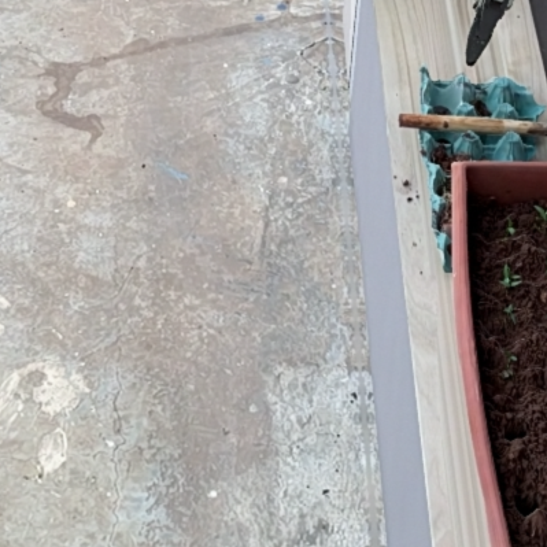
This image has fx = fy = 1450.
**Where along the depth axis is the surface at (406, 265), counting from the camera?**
About 1.63m

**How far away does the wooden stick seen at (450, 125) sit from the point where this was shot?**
About 1.71m

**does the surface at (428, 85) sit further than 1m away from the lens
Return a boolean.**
True

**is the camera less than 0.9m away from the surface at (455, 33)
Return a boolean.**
False

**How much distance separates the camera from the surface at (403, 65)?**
About 1.84m

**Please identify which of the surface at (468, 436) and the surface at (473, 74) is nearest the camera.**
The surface at (468, 436)

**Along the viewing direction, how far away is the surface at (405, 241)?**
About 1.65m

